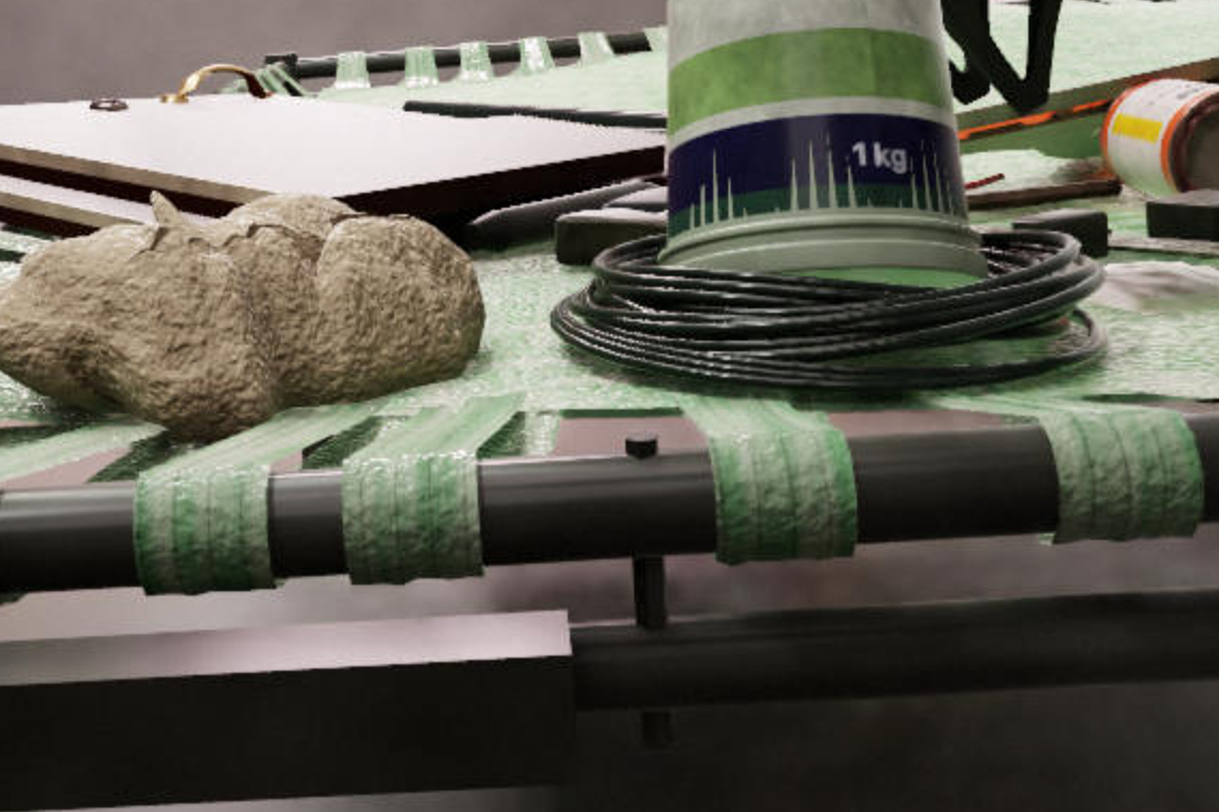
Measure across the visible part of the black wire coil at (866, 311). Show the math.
True span: about 17.7 cm
Opposite edges: (548, 315), (1081, 309)
Span in the image = sqrt((1081 - 548)^2 + (315 - 309)^2) = 533 px
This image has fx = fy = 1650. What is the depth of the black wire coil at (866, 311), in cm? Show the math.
Depth = focal length * true span / span in the image = 1650 * 17.7 / 533 = 54.8 cm
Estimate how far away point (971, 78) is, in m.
0.786
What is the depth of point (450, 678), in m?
0.353
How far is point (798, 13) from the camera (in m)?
0.555
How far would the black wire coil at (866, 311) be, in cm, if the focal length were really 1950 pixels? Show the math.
Depth = focal length * true span / span in the image = 1950 * 17.7 / 533 = 64.8 cm
